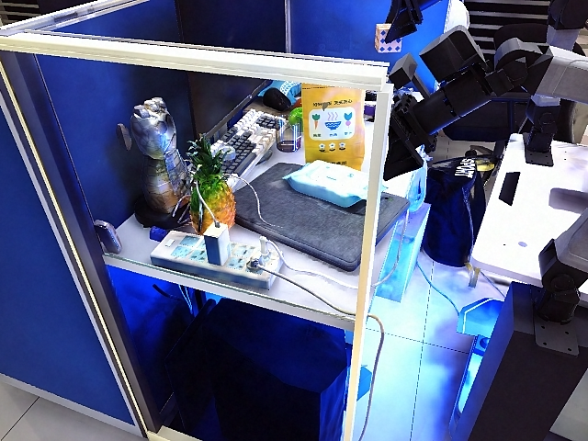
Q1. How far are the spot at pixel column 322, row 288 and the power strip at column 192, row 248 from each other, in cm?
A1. roughly 28.1 cm

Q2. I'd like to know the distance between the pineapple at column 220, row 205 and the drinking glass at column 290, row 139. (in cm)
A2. roughly 42.5 cm

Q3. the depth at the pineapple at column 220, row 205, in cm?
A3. roughly 94.0 cm

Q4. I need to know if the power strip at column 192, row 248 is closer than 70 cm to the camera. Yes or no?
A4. no

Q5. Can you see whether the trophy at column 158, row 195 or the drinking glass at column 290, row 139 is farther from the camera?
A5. the drinking glass

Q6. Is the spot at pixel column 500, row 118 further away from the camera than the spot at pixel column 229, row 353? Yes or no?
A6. yes

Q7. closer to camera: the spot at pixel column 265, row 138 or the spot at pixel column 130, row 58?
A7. the spot at pixel column 130, row 58

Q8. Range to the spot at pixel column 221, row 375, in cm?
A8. roughly 115.3 cm

